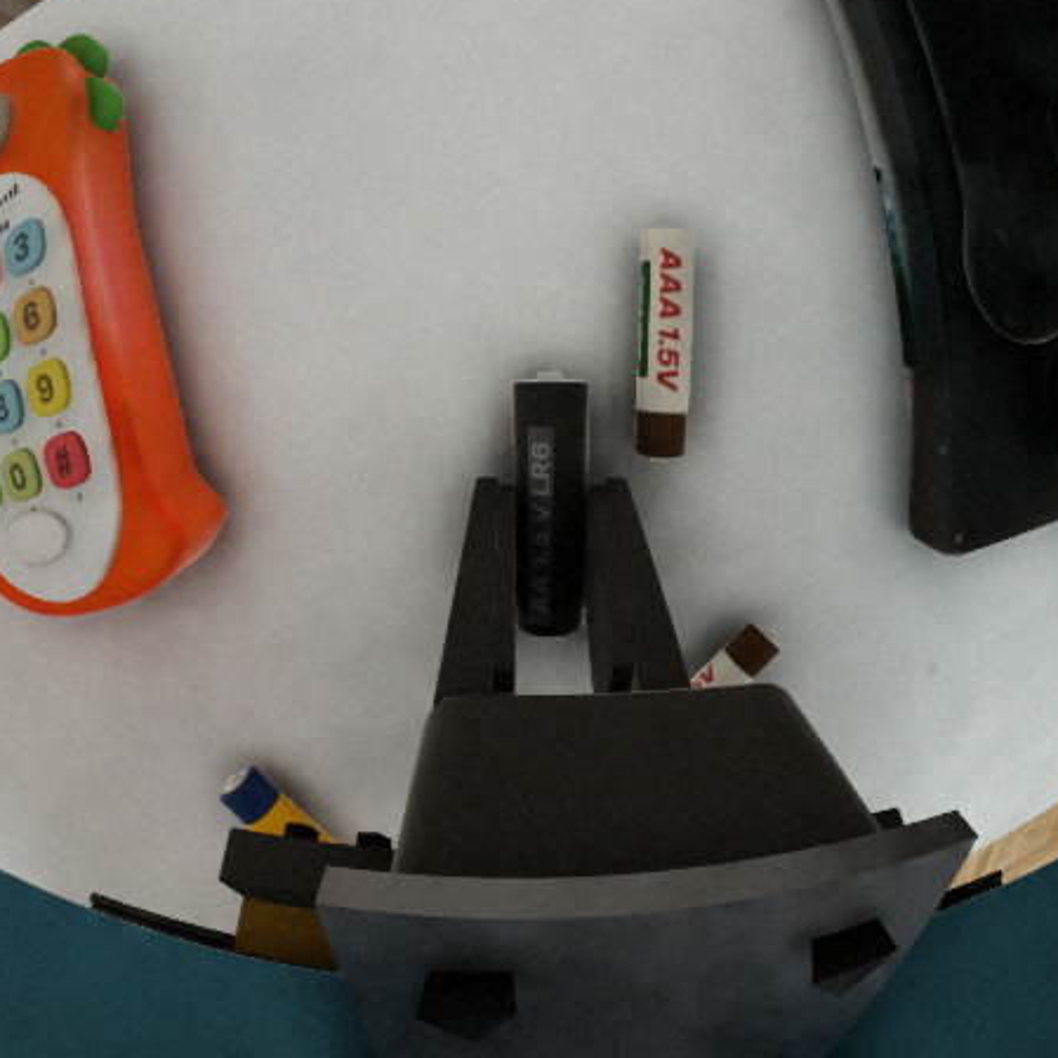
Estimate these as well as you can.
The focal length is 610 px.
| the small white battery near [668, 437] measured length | 0.04 meters |
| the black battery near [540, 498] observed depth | 0.11 meters |
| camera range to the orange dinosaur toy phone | 0.10 meters |
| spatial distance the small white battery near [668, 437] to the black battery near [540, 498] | 0.03 meters |
